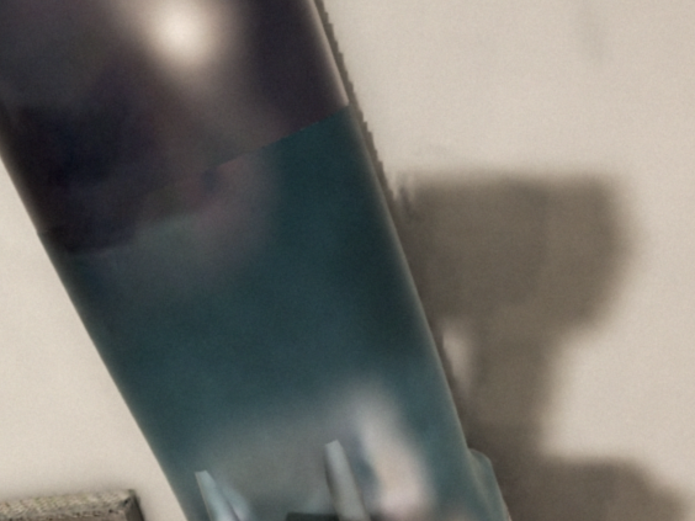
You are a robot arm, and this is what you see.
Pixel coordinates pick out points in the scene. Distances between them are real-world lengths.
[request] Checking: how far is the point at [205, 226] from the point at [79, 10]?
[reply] about 1.4 inches
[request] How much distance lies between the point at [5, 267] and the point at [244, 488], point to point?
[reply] about 3.9 inches
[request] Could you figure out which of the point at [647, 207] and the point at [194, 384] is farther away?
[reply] the point at [647, 207]
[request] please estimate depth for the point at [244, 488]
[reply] about 4.6 inches
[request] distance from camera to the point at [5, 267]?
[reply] about 6.8 inches
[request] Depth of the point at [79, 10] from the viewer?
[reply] about 3.8 inches
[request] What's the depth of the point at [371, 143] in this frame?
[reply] about 6.4 inches
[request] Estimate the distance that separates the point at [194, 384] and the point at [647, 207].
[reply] about 4.3 inches
